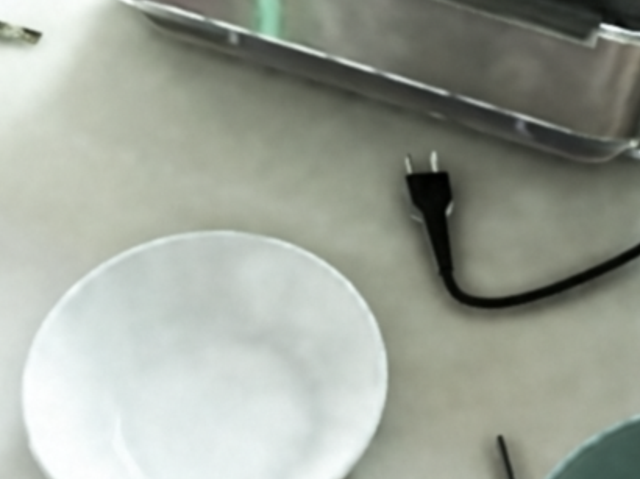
Operator: Which is the more faraway one, the point at x=230, y=150 or the white bowl at x=153, y=397? Return JSON.
Robot: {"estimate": "point at x=230, y=150"}
Operator: Between the white bowl at x=153, y=397 and the point at x=400, y=175, how far is it, in cm? Roughly is fine. Return JSON.
Robot: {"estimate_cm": 17}
Operator: How far apart are the point at x=244, y=298 and the unplugged power cable at x=433, y=195 in real space, point to point, in cm? Roughly is fine. Return JSON.
Robot: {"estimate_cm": 10}
Operator: i need the depth for the point at x=244, y=298
(in cm) Roughly is fine. Return JSON.
Robot: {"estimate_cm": 48}
Operator: Which is nearer in depth, the point at x=400, y=175 or the point at x=593, y=119? Return JSON.
Robot: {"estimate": "point at x=593, y=119"}
